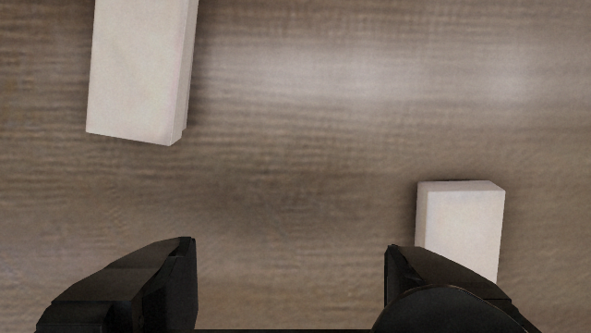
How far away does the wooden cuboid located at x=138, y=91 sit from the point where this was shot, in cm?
14.5 cm
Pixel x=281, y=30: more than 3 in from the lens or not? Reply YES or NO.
YES
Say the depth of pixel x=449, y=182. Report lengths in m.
0.180 m
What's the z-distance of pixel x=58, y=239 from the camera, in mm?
190 mm
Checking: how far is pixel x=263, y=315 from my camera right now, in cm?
19.9 cm
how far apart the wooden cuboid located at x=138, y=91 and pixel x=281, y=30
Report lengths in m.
0.058 m
